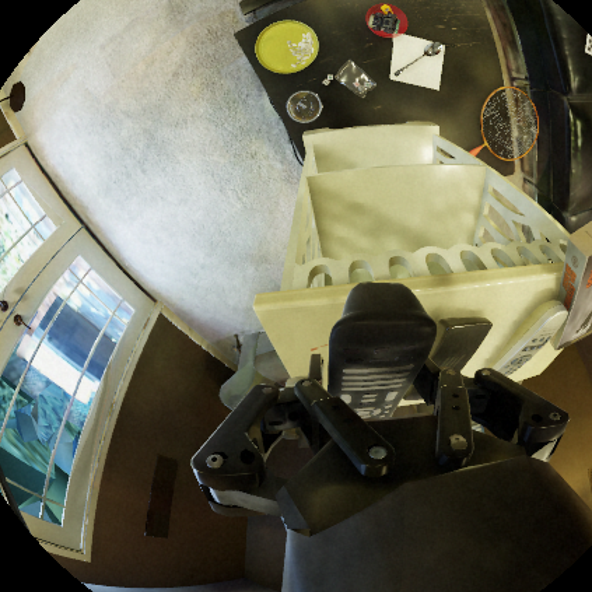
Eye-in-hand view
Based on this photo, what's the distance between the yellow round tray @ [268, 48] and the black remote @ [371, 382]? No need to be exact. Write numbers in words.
eighty-eight centimetres
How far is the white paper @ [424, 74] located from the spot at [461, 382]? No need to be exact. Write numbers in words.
eighty-nine centimetres
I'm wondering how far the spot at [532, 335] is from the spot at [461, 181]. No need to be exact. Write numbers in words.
thirty-seven centimetres
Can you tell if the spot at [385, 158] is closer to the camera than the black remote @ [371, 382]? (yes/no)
no
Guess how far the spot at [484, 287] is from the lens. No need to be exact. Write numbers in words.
seventeen centimetres
